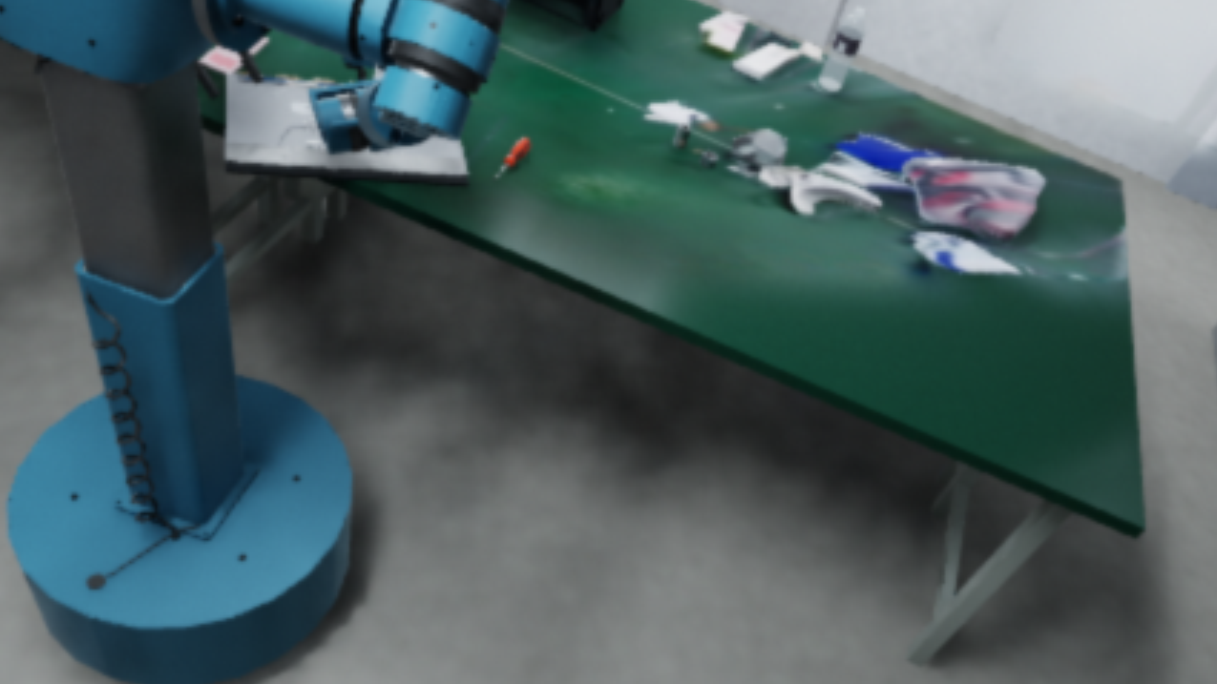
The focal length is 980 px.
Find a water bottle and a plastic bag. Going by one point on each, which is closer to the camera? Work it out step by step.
Water bottle: at (834, 72), depth ≈ 238.2 cm
Plastic bag: at (986, 198), depth ≈ 216.3 cm
Comparison: 216.3 < 238.2
Closer to the camera: plastic bag
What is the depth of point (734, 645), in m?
2.183
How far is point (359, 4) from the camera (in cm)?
99.2
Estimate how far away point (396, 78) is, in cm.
99.5
